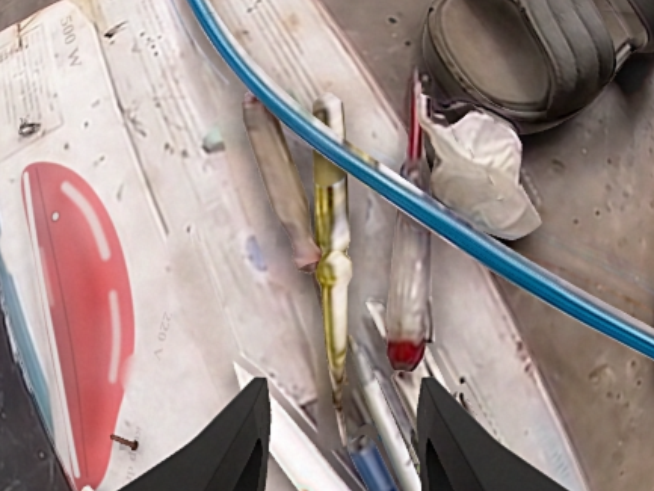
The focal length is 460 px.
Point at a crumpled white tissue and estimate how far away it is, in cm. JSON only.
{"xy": [490, 176], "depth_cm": 17.0}
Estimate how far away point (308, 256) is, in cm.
17.2
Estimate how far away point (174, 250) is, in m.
0.19
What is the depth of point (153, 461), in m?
0.17
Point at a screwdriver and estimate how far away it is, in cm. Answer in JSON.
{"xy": [293, 197], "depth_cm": 17.7}
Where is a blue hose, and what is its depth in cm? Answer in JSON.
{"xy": [204, 12], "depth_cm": 19.8}
